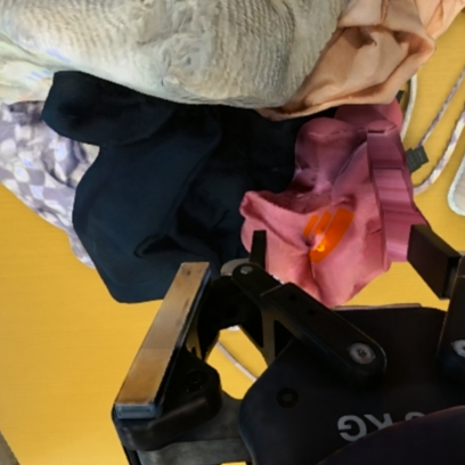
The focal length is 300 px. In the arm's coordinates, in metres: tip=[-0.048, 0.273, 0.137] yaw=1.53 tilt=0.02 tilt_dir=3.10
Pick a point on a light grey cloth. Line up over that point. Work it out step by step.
Light grey cloth: at (228, 24)
Where the gripper would land: (320, 204)
Gap right in the picture ~ -0.054 m
Gap up in the picture ~ 0.110 m
Picture right, in the arm's axes = (cos(yaw), sin(yaw)) = (cos(1.53), sin(1.53)) = (0.041, 0.999)
Picture up, in the arm's axes = (-sin(yaw), cos(yaw)) = (-0.999, 0.041)
Move = gap right * picture right + gap up * picture up = -0.054 * (0.041, 0.999) + 0.110 * (-0.999, 0.041) = (-0.112, -0.049) m
New position = tip + move = (-0.048, 0.273) + (-0.112, -0.049) = (-0.160, 0.224) m
Distance to move = sqrt((-0.112)**2 + (-0.049)**2) = 0.122 m
Lined up before moving (within 0.02 m)? 0.122 >= 0.02, so no
